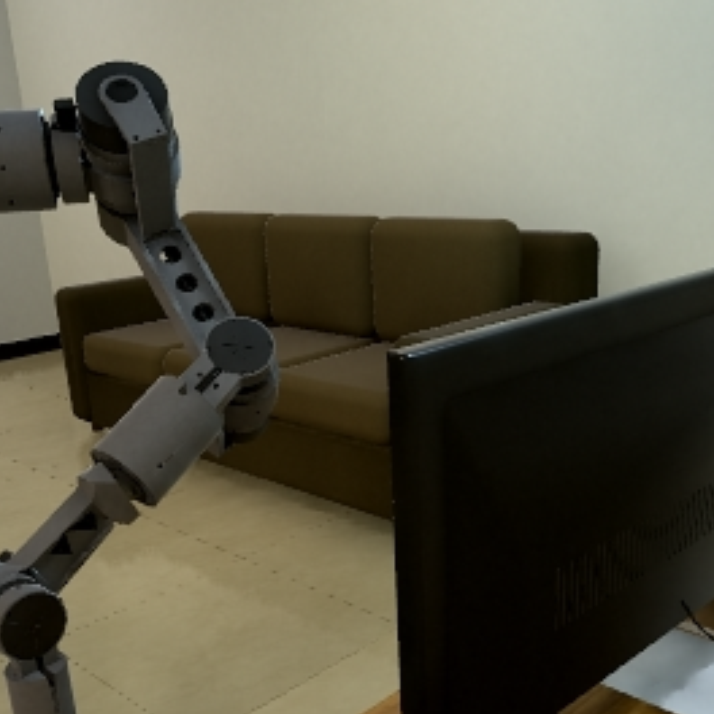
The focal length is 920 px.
The distance from the camera to the spot at 555,342 is 0.909 metres.
From where the picture was taken, the spot at 596,458 is about 0.944 metres away.
The estimated distance from the black television at pixel 596,442 to the spot at 636,680 is 0.387 metres.
Looking through the camera, the black television at pixel 596,442 is about 0.946 metres away.
